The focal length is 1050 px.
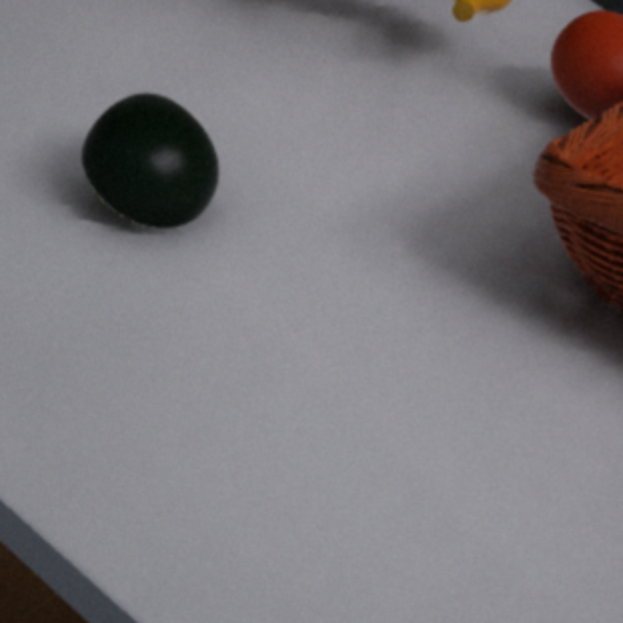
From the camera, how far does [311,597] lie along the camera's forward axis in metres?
0.308

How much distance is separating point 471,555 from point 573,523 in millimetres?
39

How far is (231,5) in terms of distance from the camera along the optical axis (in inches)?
26.29

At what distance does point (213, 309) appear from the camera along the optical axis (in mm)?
414

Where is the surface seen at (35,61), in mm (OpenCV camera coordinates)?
(-152, -138, 576)

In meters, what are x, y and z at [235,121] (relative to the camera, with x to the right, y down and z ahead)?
(-0.039, -0.098, 0.542)

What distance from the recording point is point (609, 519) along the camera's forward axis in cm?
34.6

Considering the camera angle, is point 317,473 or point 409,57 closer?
point 317,473

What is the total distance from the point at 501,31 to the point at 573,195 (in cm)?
32.1

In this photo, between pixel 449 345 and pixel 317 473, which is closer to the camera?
pixel 317 473

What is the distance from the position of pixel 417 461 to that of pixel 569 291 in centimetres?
13.1

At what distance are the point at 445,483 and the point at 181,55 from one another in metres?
0.344

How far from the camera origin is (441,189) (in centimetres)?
50.7

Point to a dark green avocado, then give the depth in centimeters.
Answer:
[129, 143], 43.4 centimeters

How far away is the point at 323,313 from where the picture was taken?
1.374 feet

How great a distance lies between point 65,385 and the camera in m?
0.370

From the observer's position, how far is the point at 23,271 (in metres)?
0.421
